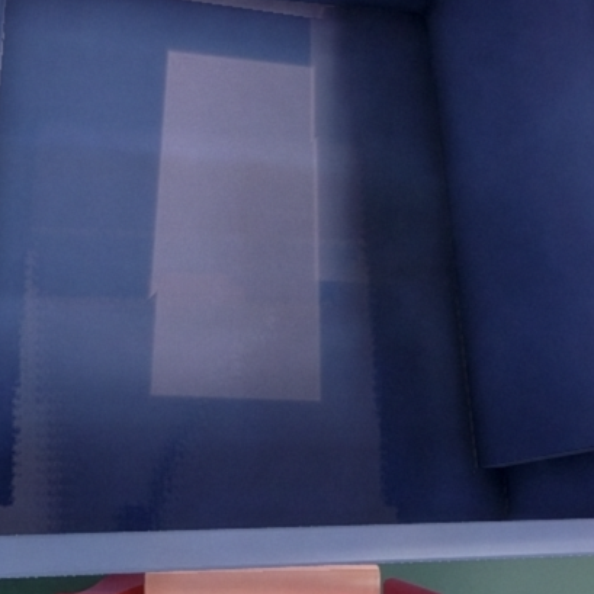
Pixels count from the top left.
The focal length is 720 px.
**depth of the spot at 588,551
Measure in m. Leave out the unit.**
0.087

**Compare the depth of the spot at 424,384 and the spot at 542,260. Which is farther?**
spot at 424,384

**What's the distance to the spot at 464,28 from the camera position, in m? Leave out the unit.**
0.174

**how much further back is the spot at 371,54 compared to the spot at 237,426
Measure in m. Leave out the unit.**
0.038

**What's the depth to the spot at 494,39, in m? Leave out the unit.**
0.159

